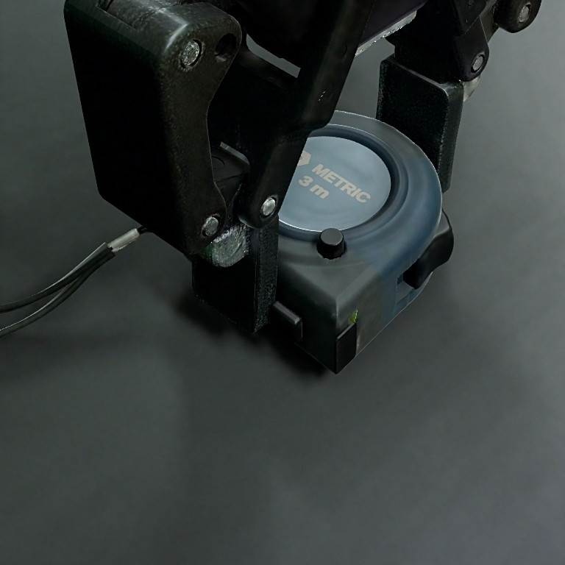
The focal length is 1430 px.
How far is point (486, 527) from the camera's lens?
1.080 ft

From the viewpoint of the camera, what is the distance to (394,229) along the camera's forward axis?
1.149 ft

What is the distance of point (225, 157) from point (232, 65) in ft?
0.069

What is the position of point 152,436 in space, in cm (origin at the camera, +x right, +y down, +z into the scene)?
(-3.1, 3.7, 34.6)

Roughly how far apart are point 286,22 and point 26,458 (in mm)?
123

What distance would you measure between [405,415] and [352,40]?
9.9 cm

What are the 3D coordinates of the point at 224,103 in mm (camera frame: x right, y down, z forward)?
(-13, -39, 315)

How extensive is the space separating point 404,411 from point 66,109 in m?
0.151

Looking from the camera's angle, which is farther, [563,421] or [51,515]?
[563,421]

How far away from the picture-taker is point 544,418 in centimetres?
35.3

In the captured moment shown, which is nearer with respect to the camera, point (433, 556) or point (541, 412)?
point (433, 556)

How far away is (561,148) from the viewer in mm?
427

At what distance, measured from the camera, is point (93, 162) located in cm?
30.5

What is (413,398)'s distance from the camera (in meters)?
0.356

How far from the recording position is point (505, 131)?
0.432 metres

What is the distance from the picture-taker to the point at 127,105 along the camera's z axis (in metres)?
0.279

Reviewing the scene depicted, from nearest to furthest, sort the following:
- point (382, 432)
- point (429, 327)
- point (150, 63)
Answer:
point (150, 63)
point (382, 432)
point (429, 327)

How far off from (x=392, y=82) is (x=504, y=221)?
57 millimetres

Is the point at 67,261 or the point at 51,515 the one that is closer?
the point at 51,515

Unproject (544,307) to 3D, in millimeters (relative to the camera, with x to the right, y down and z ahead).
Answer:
(69, 7, 380)

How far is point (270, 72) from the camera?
0.314 metres

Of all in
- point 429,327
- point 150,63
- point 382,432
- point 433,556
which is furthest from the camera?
point 429,327

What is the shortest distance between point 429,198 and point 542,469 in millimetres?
72
